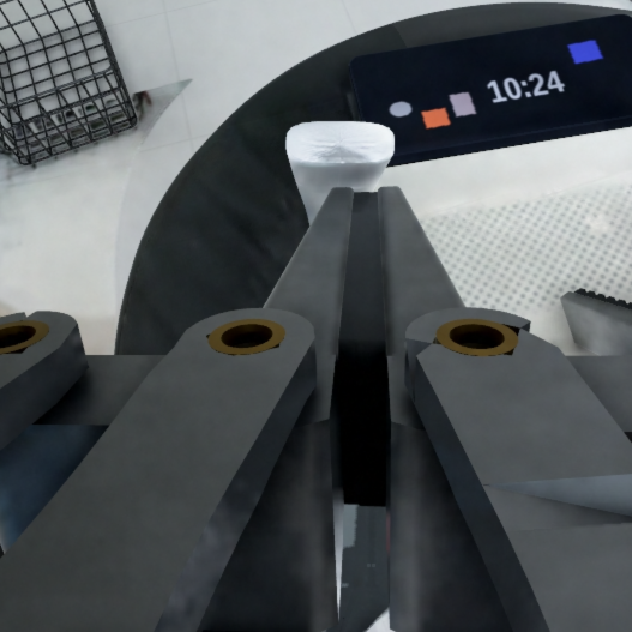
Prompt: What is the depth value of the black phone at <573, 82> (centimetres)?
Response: 28.0

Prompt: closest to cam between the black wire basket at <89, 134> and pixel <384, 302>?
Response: pixel <384, 302>

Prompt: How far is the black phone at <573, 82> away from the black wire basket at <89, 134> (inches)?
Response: 28.9

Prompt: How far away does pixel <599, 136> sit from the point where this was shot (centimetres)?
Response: 24.6

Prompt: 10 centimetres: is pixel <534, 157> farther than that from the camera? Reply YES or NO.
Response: YES.

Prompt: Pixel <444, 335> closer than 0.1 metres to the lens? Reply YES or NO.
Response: YES.

